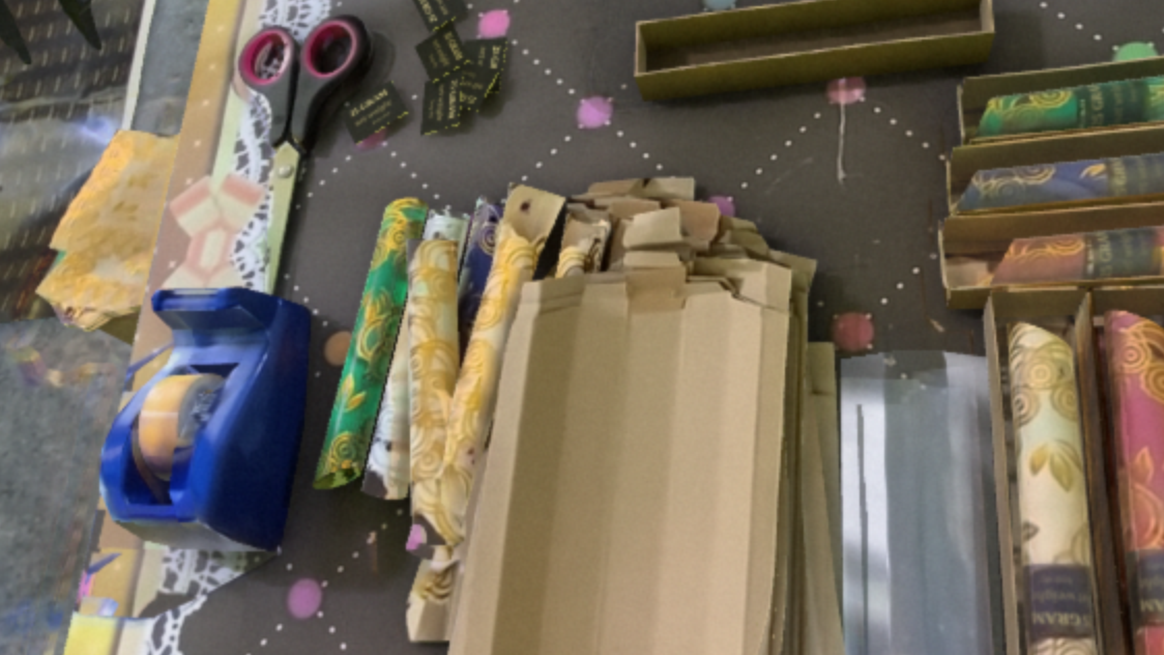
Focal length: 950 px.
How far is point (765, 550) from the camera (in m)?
0.286
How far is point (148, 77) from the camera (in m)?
0.790
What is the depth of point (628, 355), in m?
0.317
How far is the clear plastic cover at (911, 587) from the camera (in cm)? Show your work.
Real span ≈ 4.4 cm
Opposite edges: (843, 591), (999, 582)
Span in the image = √((999 - 843)² + (591 - 582)²) = 156 px
Depth = focal length · real span / span in the image = 950 · 4.4 / 156 = 26.8 cm
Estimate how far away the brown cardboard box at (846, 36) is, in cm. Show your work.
Real span ≈ 13.0 cm
Opposite edges: (636, 66), (992, 16)
Span in the image = √((992 - 636)² + (66 - 16)²) = 359 px
Depth = focal length · real span / span in the image = 950 · 13.0 / 359 = 34.4 cm
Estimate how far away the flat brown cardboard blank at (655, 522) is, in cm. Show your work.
Real span ≈ 9.5 cm
Opposite edges: (483, 499), (776, 539)
Span in the image = √((776 - 483)² + (539 - 499)²) = 296 px
Depth = focal length · real span / span in the image = 950 · 9.5 / 296 = 30.5 cm
